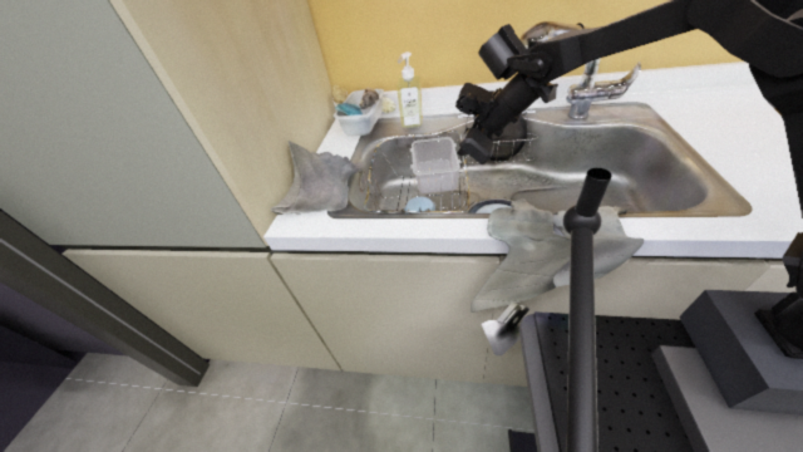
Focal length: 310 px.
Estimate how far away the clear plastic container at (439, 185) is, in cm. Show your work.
Real size ≈ 14.6 cm
Edges: (412, 168), (461, 162)
Apparent size = √((461 − 412)² + (168 − 162)²) = 49 px
Depth = focal length × real size / apparent size = 310 × 14.6 / 49 = 92.4 cm
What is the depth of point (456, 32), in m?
0.897
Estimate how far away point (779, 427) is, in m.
0.409
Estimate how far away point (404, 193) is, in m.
1.039
